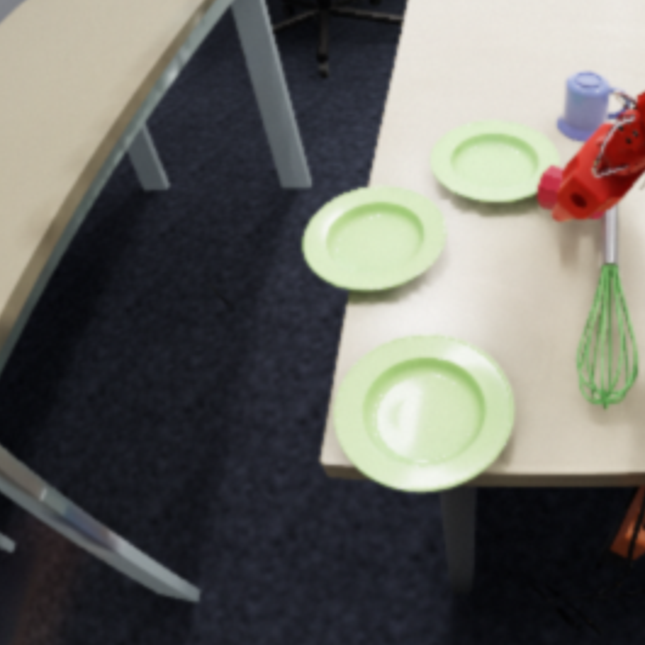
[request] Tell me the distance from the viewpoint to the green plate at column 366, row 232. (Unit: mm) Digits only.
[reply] 570
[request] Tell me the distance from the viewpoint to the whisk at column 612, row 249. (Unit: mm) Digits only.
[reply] 480
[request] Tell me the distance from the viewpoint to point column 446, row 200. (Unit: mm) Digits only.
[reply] 581
